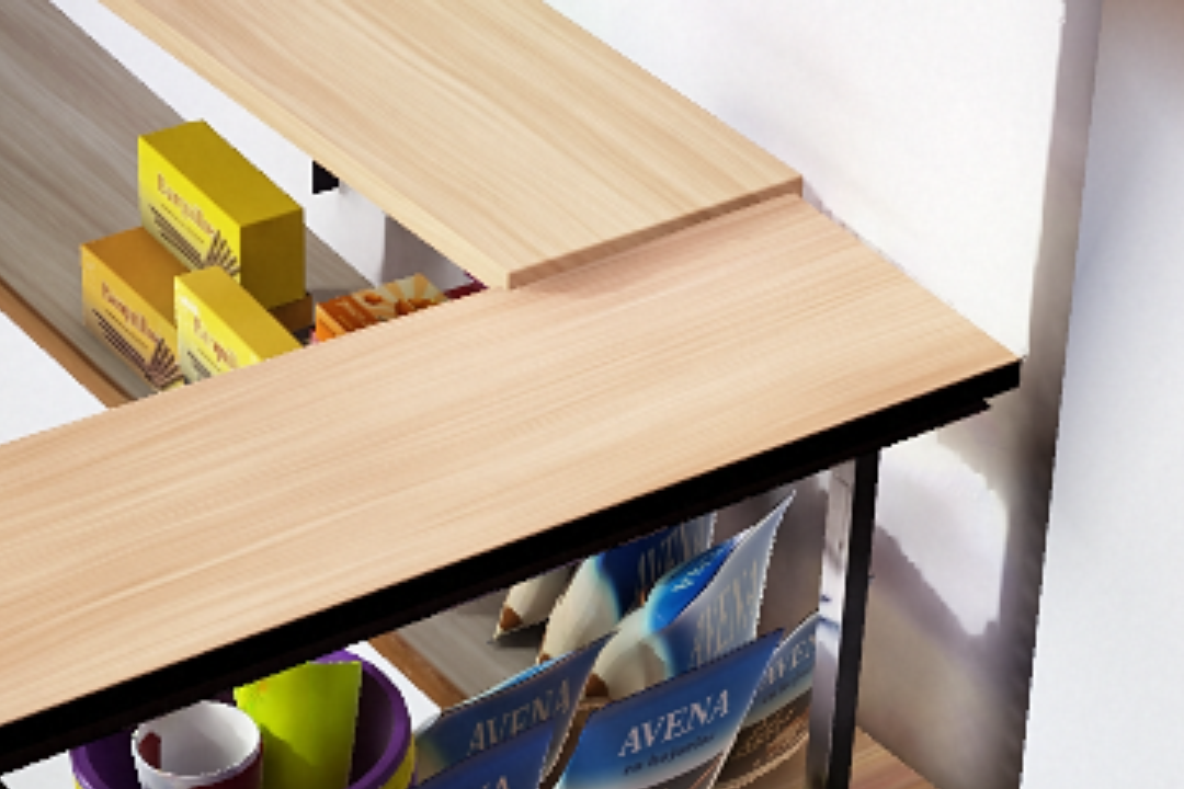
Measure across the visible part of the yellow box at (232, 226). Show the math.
Real size ~ 18.7 cm
Edge pixels: (138, 143), (305, 290)
Size in the image = sqrt((305 - 138)**2 + (290 - 143)**2) = 222 px
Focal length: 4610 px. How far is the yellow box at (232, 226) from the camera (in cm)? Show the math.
Distance from the camera = focal length * real size / size in the image = 4610 * 18.7 / 222 = 388.3 cm
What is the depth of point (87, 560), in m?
2.860
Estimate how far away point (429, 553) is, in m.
2.883
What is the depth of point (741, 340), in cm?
309.8
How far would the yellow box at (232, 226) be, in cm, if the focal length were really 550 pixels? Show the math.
Distance from the camera = focal length * real size / size in the image = 550 * 18.7 / 222 = 46.3 cm
